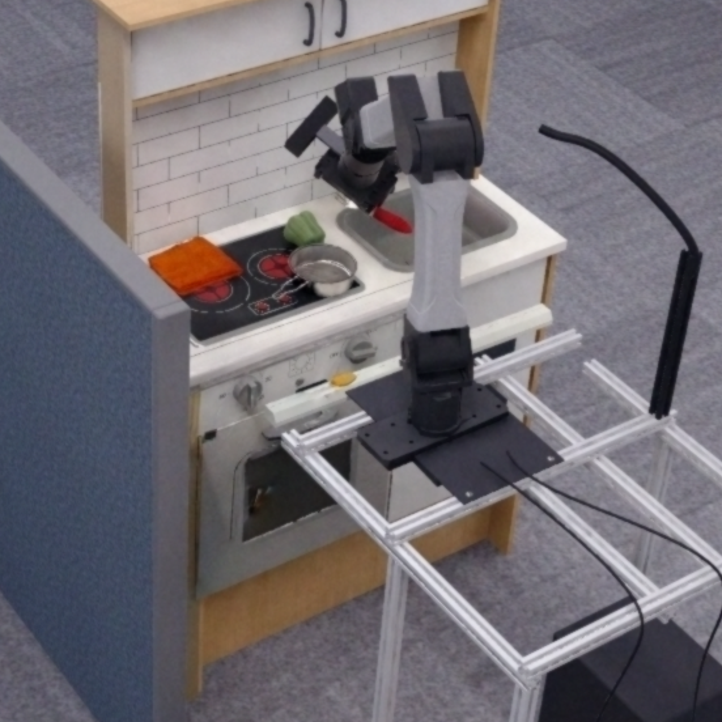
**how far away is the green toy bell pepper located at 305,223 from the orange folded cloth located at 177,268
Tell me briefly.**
Straight line: 0.20 m.

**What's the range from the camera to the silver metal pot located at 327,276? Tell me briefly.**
Estimated at 2.64 m.

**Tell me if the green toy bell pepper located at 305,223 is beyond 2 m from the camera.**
yes

